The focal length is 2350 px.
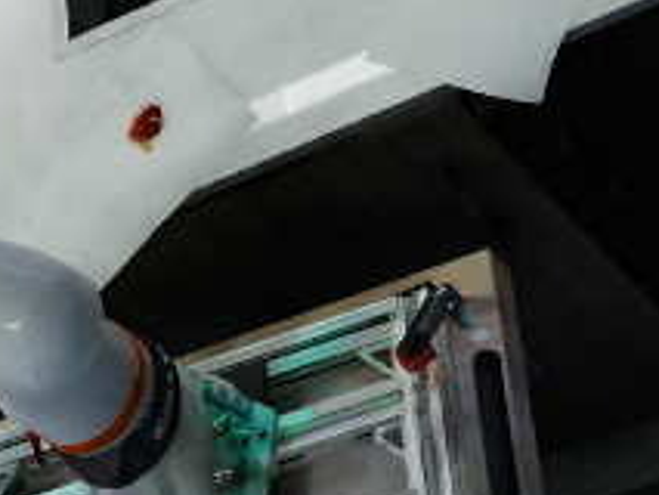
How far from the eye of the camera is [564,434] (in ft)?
8.688

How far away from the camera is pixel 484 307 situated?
2025 mm

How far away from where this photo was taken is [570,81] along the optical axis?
2.059 m

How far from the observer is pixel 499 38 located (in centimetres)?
200.3

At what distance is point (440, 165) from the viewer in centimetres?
210.4

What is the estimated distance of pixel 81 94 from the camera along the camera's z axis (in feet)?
7.272

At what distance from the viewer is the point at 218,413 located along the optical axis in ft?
6.533

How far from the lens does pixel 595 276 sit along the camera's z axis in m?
2.342
